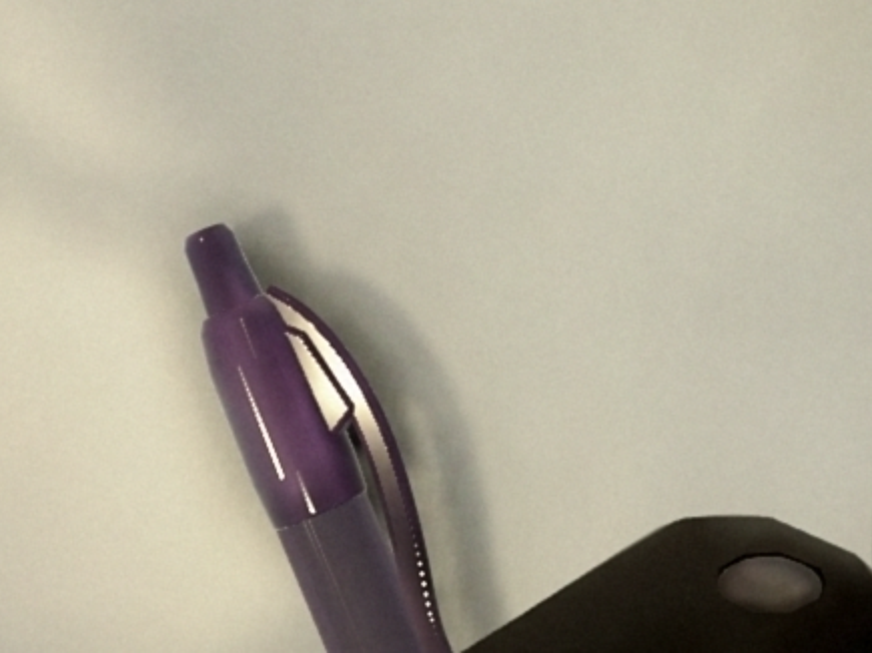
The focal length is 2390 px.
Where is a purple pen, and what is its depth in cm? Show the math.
Location: (275, 359)
Edge pixels: (246, 472), (386, 417)
Span in the image = √((386 − 246)² + (472 − 417)²) = 150 px
Real span ≈ 1.6 cm
Depth = focal length × real span ÷ span in the image = 2390 × 1.6 ÷ 150 = 25.5 cm
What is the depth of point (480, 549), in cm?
25.8
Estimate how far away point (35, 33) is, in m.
0.26
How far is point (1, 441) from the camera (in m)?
0.26
